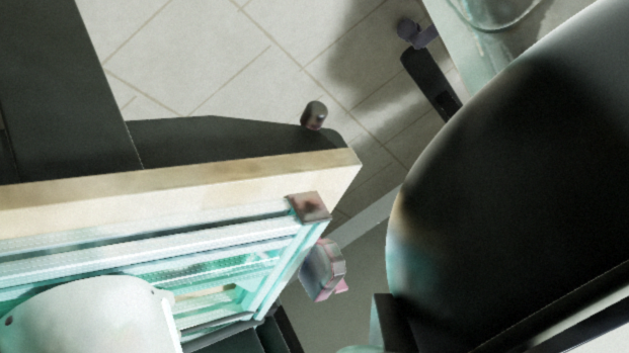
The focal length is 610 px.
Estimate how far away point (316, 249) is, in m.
0.68
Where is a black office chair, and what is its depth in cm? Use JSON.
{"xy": [426, 35], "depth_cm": 158.5}
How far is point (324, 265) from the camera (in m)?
0.67
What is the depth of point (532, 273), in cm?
11.1
